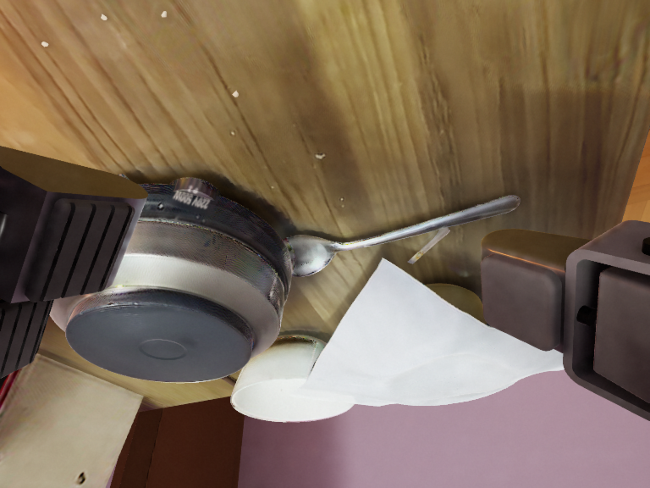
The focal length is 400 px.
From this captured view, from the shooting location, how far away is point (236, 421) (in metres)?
1.702

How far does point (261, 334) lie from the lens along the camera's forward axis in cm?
24.7

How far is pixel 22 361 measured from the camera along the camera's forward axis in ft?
0.306

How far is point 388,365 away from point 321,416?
0.575ft

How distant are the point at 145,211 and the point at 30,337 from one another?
12.7 centimetres

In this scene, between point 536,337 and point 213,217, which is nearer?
point 536,337

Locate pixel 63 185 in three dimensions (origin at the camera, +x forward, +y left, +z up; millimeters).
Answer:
(70, 46, 10)

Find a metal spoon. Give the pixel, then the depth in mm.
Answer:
(308,252), 297 mm

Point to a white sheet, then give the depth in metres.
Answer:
[418, 343], 0.266 metres

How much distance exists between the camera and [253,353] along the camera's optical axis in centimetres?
26.8

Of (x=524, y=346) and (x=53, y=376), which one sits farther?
(x=53, y=376)

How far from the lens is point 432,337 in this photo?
25.9 cm

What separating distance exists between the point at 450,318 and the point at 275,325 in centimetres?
11.0

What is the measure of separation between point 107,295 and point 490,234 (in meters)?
0.186

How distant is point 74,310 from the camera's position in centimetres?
21.3

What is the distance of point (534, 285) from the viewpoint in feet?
0.270

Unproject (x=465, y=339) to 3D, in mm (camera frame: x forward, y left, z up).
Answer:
(252, -90, -61)

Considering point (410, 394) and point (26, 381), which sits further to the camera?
point (26, 381)

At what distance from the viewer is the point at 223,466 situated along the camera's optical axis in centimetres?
153.8
